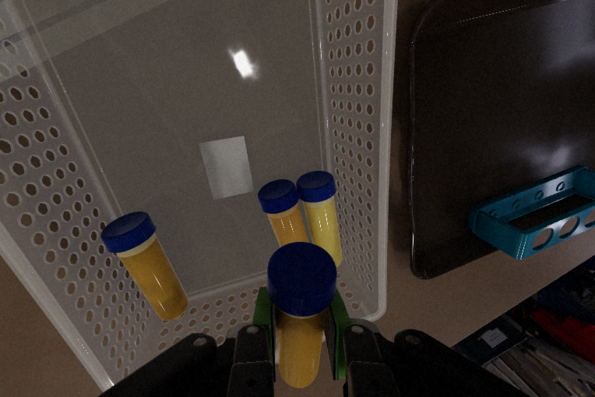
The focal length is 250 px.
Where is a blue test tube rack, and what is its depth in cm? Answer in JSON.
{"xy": [512, 203], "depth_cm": 32.0}
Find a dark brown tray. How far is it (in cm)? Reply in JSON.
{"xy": [526, 53], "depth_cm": 24.5}
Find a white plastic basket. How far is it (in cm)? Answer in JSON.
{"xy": [232, 90], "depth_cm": 18.5}
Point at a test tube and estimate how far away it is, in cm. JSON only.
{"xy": [148, 267], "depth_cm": 18.9}
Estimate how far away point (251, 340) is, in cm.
8.8
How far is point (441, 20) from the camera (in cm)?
20.4
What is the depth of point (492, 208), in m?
0.313
